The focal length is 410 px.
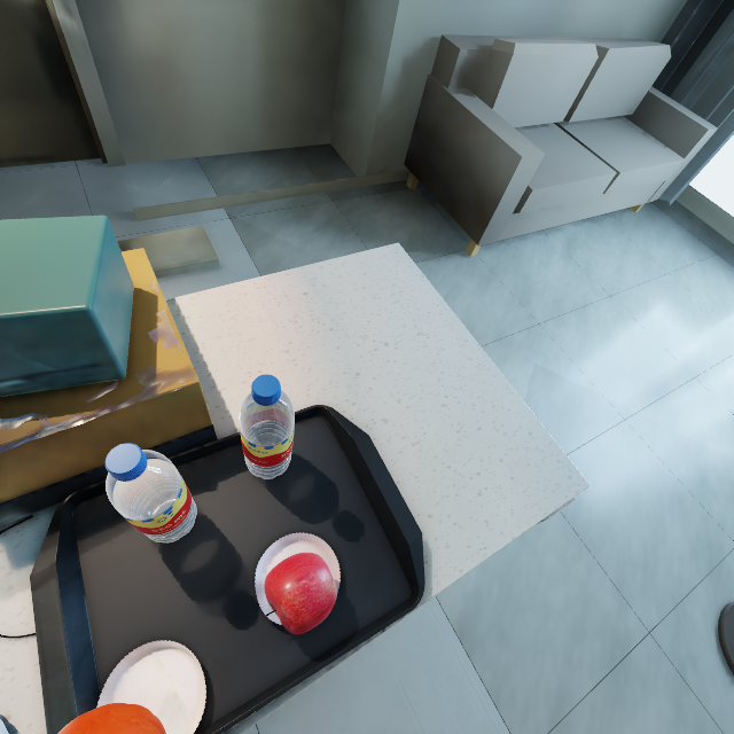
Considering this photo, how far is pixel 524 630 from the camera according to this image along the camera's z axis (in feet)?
4.296

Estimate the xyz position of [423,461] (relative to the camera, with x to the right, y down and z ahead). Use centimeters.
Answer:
(8.9, 14.9, 64.4)

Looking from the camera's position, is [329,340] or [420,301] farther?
[420,301]

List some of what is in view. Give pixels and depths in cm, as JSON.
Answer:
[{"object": "water bottle", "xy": [145, 505], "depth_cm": 39.0}, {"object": "red apple", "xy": [291, 588], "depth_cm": 43.9}]

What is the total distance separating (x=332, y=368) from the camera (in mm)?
709

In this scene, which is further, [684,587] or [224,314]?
[684,587]

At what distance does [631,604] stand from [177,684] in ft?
5.112

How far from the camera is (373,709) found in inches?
44.47

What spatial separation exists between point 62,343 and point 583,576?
1662 millimetres

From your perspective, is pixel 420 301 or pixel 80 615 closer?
pixel 80 615

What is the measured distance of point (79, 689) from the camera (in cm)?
40.8

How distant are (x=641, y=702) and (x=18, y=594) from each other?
1.661 m

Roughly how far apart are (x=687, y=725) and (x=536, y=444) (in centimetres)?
129.9

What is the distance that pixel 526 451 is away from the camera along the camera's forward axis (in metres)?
0.689

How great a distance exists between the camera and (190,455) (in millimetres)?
571

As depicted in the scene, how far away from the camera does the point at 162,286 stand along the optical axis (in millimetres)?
1806

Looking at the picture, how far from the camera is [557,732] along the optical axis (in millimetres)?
1178

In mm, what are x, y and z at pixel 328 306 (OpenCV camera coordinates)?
(-74, -116, 787)
